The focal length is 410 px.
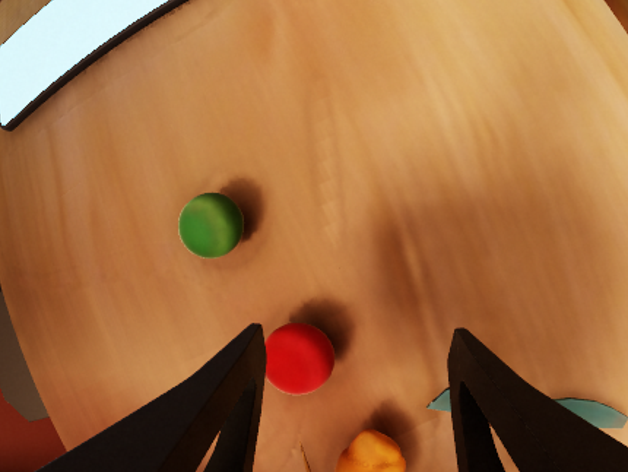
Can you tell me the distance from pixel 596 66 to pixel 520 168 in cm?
7.8

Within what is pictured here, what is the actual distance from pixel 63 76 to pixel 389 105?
0.18 metres

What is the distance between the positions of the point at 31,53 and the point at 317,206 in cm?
21.4

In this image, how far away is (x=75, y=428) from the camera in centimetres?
19.1

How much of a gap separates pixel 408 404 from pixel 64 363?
184 millimetres

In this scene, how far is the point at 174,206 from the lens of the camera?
0.620 feet

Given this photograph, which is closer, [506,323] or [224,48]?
[506,323]

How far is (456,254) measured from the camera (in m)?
0.17

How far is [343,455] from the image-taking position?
155mm

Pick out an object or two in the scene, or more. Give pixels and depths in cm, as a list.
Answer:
- phone (73,37): 19.7 cm
- red ball (291,344): 15.0 cm
- green ball (222,222): 15.8 cm

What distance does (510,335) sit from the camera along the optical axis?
163 millimetres

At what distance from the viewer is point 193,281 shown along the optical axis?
0.607ft

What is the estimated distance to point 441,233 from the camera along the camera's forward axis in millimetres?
171

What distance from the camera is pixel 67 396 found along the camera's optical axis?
19.3 centimetres

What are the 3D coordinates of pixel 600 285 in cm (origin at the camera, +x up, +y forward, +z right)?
(-2.4, 15.8, 13.4)

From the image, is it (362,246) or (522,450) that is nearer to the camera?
(522,450)

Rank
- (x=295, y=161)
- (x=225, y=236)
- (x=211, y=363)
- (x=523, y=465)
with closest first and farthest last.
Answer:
(x=523, y=465)
(x=211, y=363)
(x=225, y=236)
(x=295, y=161)

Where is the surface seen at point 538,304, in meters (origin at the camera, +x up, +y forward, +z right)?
(-0.031, 0.162, 0.100)
